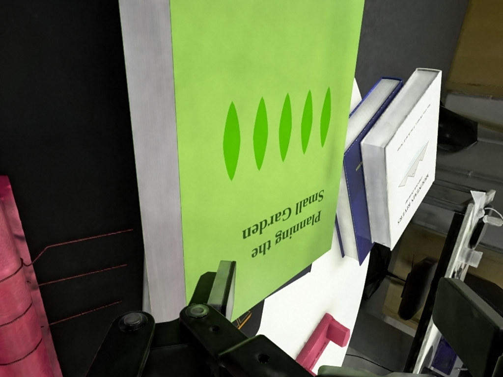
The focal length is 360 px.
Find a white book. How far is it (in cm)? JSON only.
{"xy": [408, 166], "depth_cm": 54.4}
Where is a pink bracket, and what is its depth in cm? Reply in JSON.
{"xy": [321, 340], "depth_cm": 65.2}
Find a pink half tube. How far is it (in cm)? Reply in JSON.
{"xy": [16, 301], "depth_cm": 20.4}
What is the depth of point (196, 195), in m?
0.20
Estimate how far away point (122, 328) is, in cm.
9.9
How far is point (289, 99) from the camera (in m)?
0.24
